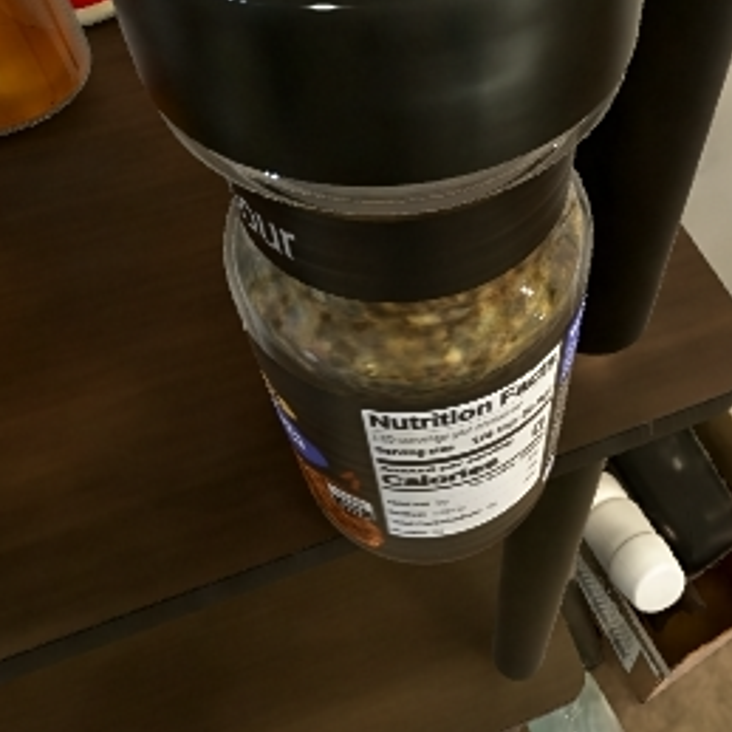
- Depth to the small bottle at (380, 320), please. No need to be exact. Reply in plain English.
- Looking through the camera, the small bottle at (380, 320) is about 10 cm away.
- Which is nearer to the camera, would you say: point (691, 55) or point (137, 284)? Reply in plain English.
- Of point (691, 55) and point (137, 284), the camera is closer to point (691, 55).
- ok so point (391, 476) and point (69, 617), which one is further away from the camera in this shot
Reply in plain English.
- Comparing point (391, 476) with point (69, 617), the object at greater depth is point (69, 617).
- Depth of point (18, 696) from the viewer? No need to be exact. Reply in plain English.
- The depth at point (18, 696) is 52 cm.
- What's the straight distance from point (691, 55) over to the small bottle at (380, 320)? No need to be exact. Reply in plain English.
- The distance separating point (691, 55) and the small bottle at (380, 320) is roughly 6 cm.
- Give the depth of point (628, 80) relative to the camera. No need to be exact. Reply in plain English.
- The distance from the camera to point (628, 80) is 11 cm.
- What is the distance between the camera and point (230, 620)? No need to be exact. Reply in plain English.
- Point (230, 620) sits 52 cm from the camera.
